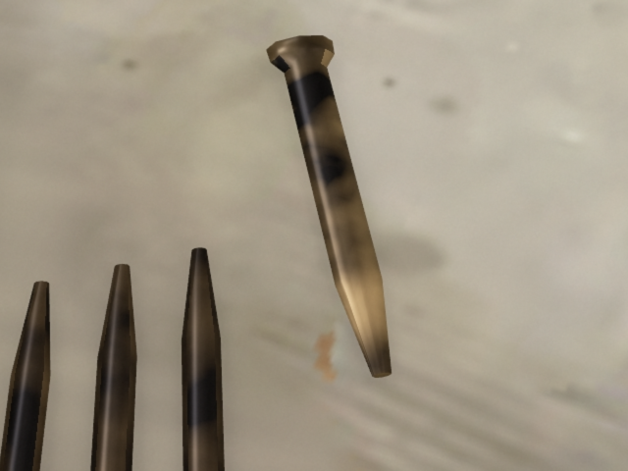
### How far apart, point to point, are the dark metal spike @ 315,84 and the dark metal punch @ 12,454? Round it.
14 centimeters.

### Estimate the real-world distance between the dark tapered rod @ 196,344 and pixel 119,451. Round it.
4 centimeters.

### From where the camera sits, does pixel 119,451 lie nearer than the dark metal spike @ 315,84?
Yes.

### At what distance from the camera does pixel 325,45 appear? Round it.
50 centimeters.

